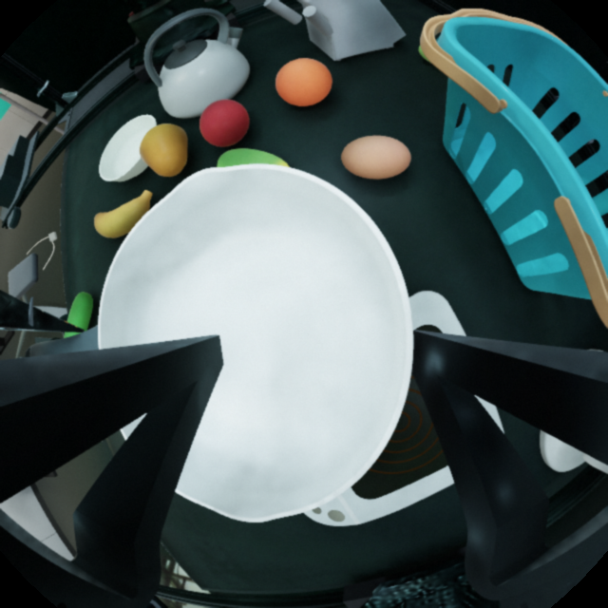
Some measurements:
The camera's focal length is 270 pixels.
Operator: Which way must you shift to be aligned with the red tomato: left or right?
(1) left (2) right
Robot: 1
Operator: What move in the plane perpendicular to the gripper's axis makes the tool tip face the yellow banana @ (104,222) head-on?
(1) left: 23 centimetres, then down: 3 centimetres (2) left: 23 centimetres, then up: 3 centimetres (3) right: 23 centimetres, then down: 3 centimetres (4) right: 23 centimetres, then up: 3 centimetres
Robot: 2
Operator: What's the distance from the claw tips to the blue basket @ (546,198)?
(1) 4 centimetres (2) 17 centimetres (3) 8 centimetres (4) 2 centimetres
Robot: 2
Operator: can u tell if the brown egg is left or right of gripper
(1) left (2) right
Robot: 2
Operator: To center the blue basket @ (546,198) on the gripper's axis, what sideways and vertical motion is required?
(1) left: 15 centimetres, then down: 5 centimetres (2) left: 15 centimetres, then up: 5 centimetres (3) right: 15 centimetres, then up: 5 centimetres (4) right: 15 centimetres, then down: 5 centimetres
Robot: 3
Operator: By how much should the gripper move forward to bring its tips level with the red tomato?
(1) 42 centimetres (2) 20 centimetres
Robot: 2
